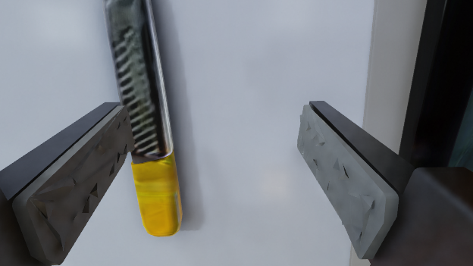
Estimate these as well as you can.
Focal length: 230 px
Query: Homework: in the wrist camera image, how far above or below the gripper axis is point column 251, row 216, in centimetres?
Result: 11.5 cm down
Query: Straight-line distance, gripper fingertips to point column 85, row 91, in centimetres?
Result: approximately 10.8 cm
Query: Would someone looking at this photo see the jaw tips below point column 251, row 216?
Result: no
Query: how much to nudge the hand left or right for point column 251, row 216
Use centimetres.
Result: 2.4 cm right
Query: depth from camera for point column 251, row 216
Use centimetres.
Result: approximately 18.6 cm
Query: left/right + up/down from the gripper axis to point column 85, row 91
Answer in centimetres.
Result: 8.0 cm left, 1.1 cm down
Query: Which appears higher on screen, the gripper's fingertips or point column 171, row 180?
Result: the gripper's fingertips
